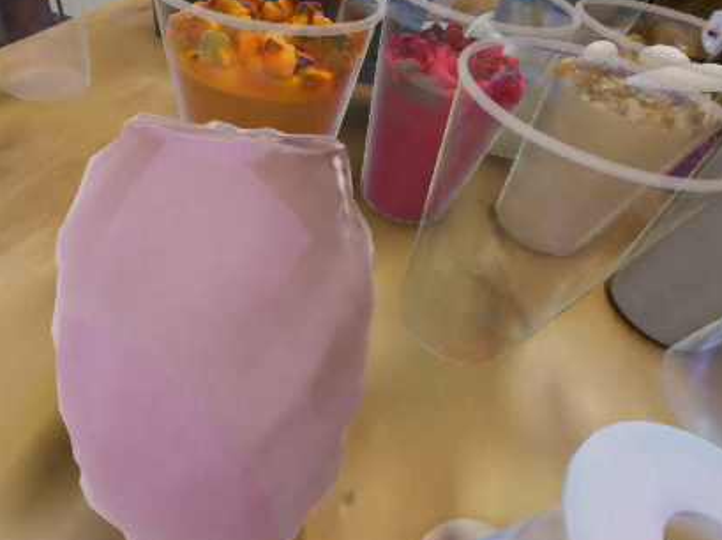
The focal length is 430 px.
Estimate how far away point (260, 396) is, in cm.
8.1
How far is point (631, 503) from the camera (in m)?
0.085
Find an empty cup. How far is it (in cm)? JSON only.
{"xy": [574, 154], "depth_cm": 11.1}
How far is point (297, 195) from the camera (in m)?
0.084
